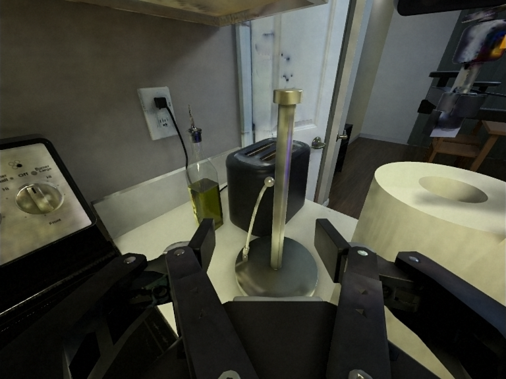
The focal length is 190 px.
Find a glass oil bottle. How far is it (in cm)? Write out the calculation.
Position in the image: (203, 191)
Edge pixels: (188, 189), (218, 183)
Size in the image = √((218 − 188)² + (189 − 183)²) = 31 px
Actual size ≈ 7.2 cm
Depth = focal length × actual size / size in the image = 190 × 7.2 / 31 = 44.1 cm
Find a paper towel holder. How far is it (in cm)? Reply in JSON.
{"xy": [279, 266], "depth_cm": 38.9}
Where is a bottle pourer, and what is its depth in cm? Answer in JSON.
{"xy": [192, 137], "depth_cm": 38.8}
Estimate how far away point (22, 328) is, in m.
0.32
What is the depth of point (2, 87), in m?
0.31
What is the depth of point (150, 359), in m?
0.28
